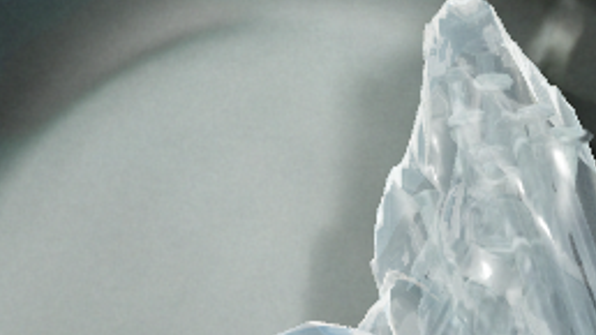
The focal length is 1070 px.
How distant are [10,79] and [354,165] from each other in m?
0.076

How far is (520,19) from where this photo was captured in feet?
0.685

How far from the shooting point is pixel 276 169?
219 mm

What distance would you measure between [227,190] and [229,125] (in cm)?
1.4

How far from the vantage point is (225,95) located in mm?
227

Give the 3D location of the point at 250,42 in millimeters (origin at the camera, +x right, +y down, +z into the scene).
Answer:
(-10, -26, 229)

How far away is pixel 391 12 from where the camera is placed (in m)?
0.222

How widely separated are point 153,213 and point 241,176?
2.0 centimetres

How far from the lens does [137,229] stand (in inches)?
8.70

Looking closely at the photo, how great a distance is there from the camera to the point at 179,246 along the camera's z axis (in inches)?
8.59

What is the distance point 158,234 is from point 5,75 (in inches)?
1.90

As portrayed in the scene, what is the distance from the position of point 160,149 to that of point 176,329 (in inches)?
1.52

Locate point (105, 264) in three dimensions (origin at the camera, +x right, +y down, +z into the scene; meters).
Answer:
(-0.040, 0.020, 0.220)

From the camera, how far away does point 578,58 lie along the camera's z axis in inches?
8.01

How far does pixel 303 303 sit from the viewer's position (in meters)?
0.210

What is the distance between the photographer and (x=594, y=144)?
204mm

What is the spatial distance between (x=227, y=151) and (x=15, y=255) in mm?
50

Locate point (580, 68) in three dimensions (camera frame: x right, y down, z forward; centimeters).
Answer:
(5.3, -1.9, 20.4)
